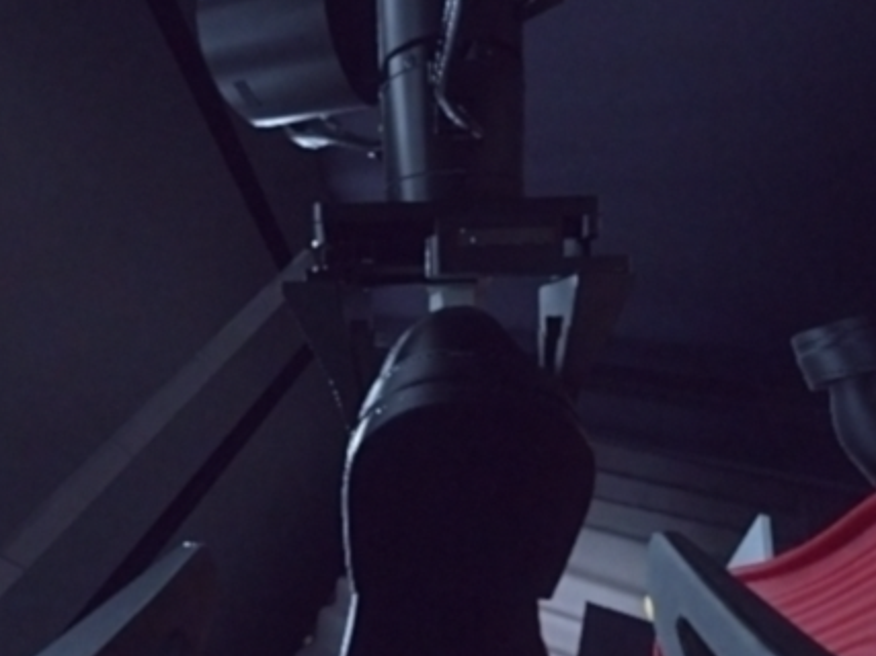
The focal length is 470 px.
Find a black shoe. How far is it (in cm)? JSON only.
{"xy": [421, 507], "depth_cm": 14.9}
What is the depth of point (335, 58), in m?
0.181
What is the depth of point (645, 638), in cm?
157.8
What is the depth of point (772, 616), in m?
0.071
